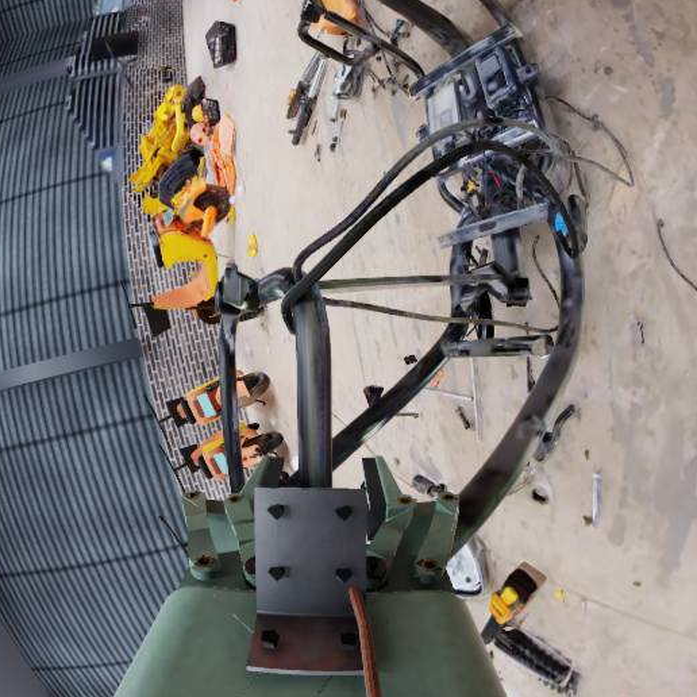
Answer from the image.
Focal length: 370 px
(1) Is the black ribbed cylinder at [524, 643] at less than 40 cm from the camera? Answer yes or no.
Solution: No.
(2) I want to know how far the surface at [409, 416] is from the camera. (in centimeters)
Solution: 97.9
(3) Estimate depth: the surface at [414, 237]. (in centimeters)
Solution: 78.5
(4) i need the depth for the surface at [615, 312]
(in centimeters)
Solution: 41.1
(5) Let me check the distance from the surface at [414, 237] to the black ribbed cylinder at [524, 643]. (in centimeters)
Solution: 98.6
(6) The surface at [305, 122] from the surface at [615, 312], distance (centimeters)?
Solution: 109.5
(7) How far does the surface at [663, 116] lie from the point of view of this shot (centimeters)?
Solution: 25.9
